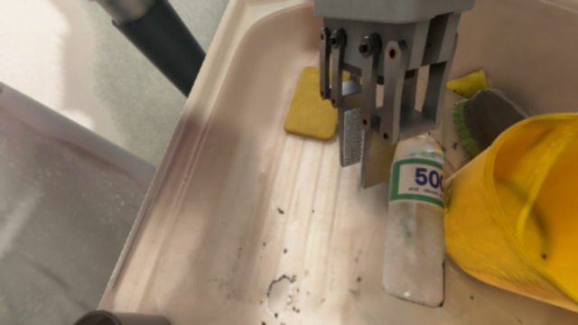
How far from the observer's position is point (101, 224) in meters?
0.49

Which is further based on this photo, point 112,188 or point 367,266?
point 112,188

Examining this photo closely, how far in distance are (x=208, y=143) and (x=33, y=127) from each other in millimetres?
324

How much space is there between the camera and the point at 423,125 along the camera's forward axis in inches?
5.17

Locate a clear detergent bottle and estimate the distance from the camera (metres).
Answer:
[414,174], 0.242 metres

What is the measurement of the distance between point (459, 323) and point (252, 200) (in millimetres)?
252

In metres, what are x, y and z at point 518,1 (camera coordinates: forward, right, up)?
(0.258, 0.255, 0.179)

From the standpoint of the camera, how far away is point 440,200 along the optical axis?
0.764 feet

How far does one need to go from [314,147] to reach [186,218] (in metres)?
0.18

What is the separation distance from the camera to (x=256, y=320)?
0.776ft

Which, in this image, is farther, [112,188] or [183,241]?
[112,188]

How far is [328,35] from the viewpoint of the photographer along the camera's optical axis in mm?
164

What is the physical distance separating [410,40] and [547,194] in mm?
297

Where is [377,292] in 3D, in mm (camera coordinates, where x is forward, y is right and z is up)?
(247, 94, -139)

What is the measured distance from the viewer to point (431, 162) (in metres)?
0.24

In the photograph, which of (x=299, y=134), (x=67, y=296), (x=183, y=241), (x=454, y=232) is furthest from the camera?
(x=67, y=296)

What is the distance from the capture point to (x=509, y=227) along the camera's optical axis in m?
0.16

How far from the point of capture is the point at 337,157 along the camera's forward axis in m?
0.31
